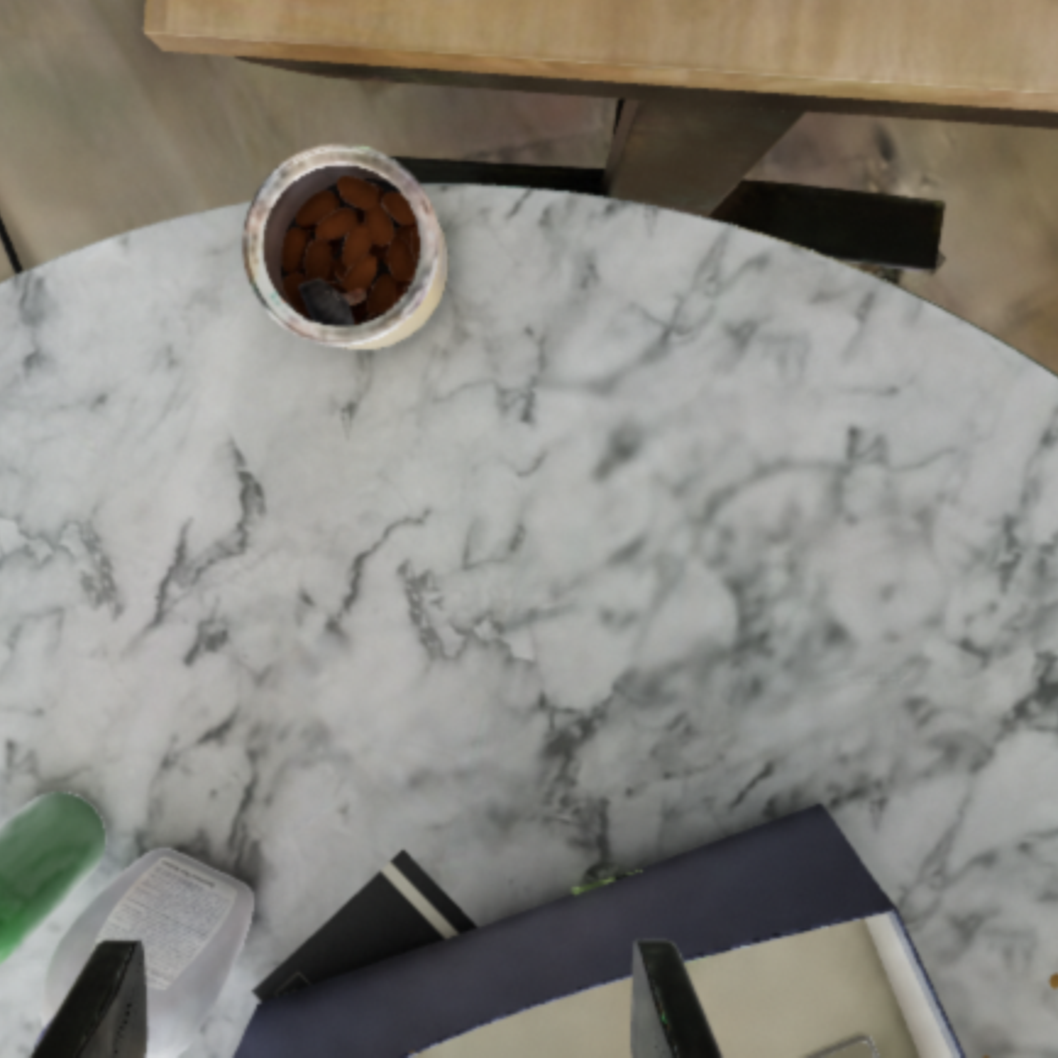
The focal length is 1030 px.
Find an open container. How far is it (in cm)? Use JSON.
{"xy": [387, 255], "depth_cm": 48.8}
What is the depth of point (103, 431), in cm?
51.8
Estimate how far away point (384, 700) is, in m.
0.512
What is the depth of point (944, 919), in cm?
49.0
